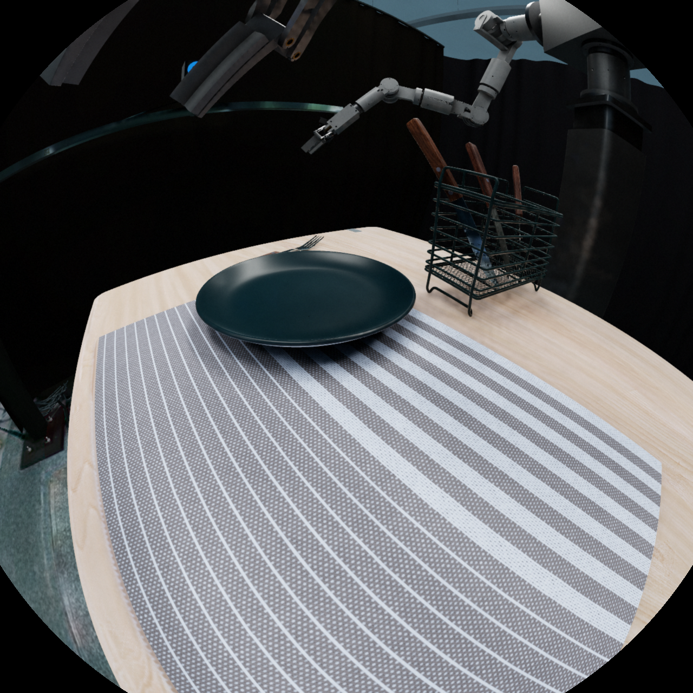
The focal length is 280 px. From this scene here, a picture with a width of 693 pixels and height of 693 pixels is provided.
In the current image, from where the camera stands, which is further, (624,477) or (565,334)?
(565,334)

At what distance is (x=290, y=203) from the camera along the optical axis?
1442 mm

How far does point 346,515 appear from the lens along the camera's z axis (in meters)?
0.12

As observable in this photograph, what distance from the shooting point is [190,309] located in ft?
0.88

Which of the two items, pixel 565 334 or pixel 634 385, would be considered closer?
pixel 634 385

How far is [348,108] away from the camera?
620 mm

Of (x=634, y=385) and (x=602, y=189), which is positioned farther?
(x=602, y=189)

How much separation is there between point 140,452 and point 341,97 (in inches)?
71.89

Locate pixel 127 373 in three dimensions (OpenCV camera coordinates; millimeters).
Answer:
(-180, 22, 183)

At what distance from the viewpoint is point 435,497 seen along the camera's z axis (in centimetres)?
12.2

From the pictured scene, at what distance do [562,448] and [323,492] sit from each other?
154 millimetres

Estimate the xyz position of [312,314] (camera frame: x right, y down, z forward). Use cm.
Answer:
(-3.0, -2.8, 24.6)

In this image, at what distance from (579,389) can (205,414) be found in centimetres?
29.5

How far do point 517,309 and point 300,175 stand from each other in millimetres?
1451

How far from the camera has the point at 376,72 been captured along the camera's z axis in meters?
1.18

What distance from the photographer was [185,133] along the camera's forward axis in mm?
848

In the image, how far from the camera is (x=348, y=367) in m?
0.20
